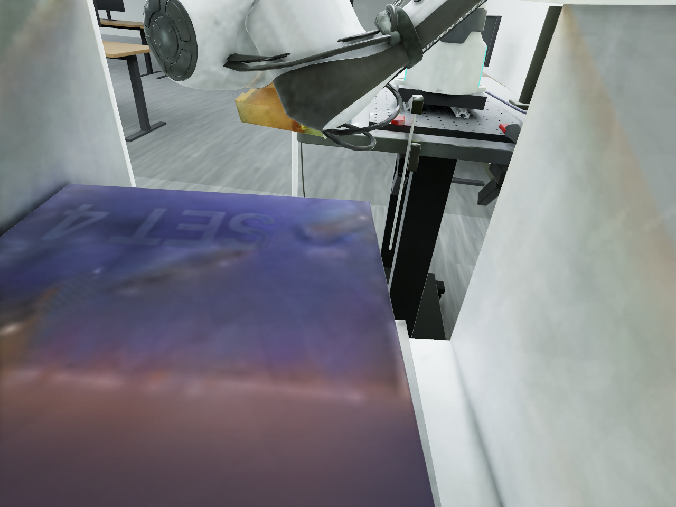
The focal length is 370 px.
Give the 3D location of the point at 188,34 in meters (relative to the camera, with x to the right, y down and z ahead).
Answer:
(-0.123, -0.181, 0.310)

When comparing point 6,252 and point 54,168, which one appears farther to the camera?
point 54,168

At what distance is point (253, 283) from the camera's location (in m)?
0.154

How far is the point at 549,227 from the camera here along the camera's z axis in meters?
0.224

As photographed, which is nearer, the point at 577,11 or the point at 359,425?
the point at 359,425

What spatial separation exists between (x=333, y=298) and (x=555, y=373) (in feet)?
0.477

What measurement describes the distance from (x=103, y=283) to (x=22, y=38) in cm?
13.6

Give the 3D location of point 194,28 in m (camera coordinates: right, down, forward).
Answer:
(-0.118, -0.185, 0.308)

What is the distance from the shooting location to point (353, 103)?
338 mm

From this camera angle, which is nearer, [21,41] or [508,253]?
[21,41]

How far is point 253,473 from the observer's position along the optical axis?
9.2cm

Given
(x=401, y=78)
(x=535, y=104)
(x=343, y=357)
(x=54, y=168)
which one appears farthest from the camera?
(x=401, y=78)

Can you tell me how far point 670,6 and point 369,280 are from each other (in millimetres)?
165

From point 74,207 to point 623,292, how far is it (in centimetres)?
26.9

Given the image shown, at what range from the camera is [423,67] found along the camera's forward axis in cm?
71.8

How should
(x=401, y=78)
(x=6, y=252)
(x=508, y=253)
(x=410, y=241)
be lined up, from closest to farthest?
(x=6, y=252) < (x=508, y=253) < (x=401, y=78) < (x=410, y=241)

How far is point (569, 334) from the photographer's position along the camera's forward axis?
7.88 inches

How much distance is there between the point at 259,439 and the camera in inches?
3.91

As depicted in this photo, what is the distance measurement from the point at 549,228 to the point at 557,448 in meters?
0.123

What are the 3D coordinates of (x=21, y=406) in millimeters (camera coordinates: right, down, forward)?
(-86, 42, 102)

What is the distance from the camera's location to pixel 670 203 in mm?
146

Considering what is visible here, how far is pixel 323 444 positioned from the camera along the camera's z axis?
0.326 feet

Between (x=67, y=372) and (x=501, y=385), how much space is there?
260mm
